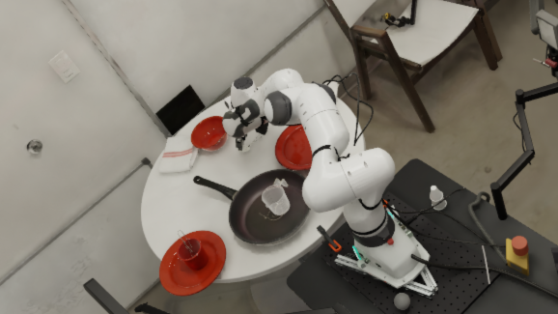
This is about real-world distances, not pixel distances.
What is the distance between the spot at (126, 292) and the spot at (232, 244), measured point to point?
Roughly 3.7 ft

What is the distance between the spot at (497, 210) and the white striped towel at pixel (175, 159), measured point to point?
Roughly 4.4 ft

What is the distance between the spot at (237, 220) and the spot at (211, 88), measured point to point?
Roughly 3.0 ft

What is the distance between the spot at (361, 0) and the spot at (505, 138), measured point to point?
Roughly 3.1 ft

